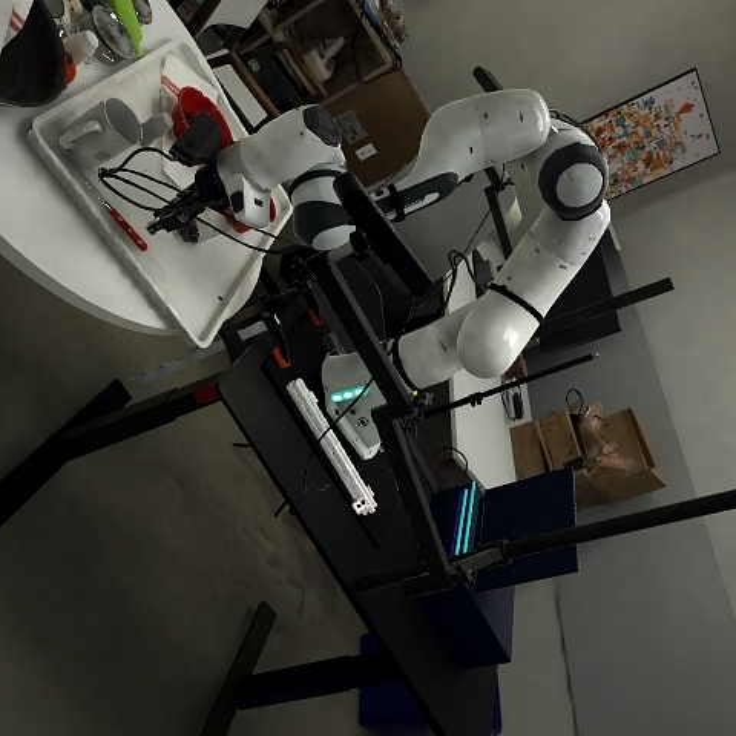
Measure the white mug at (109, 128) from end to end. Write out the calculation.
Physical size ≈ 12.8 cm
Edges: (69, 156), (134, 112)
Size in pixels = √((134 - 69)² + (156 - 112)²) = 78 px
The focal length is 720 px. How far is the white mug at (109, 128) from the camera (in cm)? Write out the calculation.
Distance = focal length × physical size / size in pixels = 720 × 12.8 / 78 = 118.2 cm
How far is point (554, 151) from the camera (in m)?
1.096
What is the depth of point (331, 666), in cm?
189.8
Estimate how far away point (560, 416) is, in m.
2.741
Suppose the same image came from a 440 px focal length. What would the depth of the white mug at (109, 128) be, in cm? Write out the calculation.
Distance = focal length × physical size / size in pixels = 440 × 12.8 / 78 = 72.2 cm
